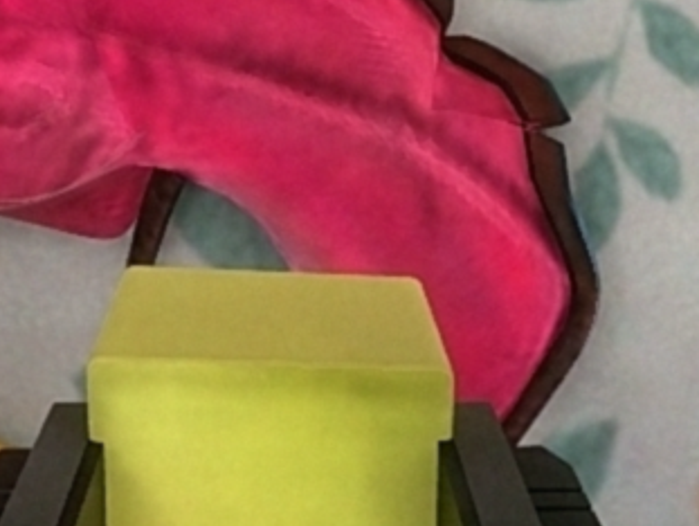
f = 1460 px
Given the yellow cube at (333, 446) and pixel (412, 19), return the one closer to the camera.
Pretty sure it's the yellow cube at (333, 446).
Give the depth of pixel (374, 158) relative to the camera.
Close to 12.2 inches.
I want the one farther from the camera, pixel (353, 398) or pixel (68, 385).
Farther: pixel (68, 385)
Pixel (572, 151) is less than 30 inches from camera, true? (Y/N)
Y
If I drew a straight line from pixel (374, 158) to the yellow cube at (333, 446), how long would it be?
approx 6.8 inches
